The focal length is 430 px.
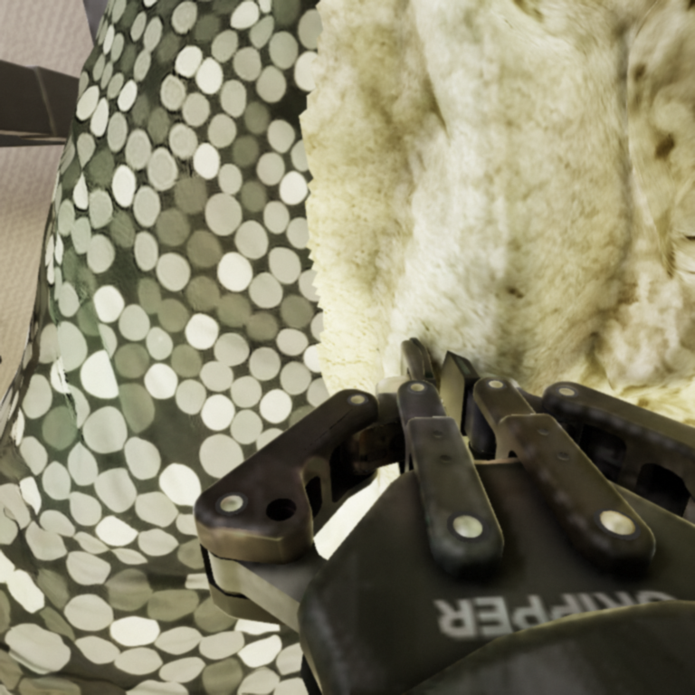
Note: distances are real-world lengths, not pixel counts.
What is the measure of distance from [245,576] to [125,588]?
0.496 m

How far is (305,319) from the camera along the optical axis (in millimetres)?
371

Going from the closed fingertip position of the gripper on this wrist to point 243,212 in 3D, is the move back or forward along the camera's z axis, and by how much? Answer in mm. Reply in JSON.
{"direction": "forward", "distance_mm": 161}

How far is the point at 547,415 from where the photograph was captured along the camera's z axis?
104 mm

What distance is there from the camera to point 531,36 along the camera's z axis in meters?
0.109

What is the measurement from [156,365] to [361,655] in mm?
367

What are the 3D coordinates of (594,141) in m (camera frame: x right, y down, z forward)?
(0.069, -0.058, 0.119)

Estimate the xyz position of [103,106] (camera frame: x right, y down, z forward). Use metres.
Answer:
(-0.203, -0.201, 0.354)

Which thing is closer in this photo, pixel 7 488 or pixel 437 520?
pixel 437 520

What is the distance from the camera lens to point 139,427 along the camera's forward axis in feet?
1.288

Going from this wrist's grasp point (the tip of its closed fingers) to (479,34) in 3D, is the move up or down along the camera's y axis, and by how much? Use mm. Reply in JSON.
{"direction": "up", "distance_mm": 83}

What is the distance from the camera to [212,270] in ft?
1.146

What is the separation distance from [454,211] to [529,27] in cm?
4.9

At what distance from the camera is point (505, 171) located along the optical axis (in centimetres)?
11.0

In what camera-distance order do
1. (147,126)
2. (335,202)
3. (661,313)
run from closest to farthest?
(661,313) → (335,202) → (147,126)

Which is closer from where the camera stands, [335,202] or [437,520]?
[437,520]

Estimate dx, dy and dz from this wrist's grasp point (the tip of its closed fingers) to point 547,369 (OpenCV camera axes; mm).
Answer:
(37, 2, -25)

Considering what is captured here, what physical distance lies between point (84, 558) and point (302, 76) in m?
0.522

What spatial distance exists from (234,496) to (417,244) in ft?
0.359

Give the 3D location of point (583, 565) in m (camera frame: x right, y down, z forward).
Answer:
(0.040, 0.037, 0.072)

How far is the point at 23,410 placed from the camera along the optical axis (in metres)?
0.443

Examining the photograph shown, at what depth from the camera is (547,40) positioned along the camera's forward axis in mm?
112

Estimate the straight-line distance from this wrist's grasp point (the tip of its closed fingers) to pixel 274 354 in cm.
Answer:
23.7

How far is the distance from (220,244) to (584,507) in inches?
12.66

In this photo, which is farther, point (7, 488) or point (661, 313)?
point (7, 488)

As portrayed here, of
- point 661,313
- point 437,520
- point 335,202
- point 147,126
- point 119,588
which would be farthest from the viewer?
point 119,588

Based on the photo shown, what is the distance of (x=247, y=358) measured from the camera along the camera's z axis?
37.6cm
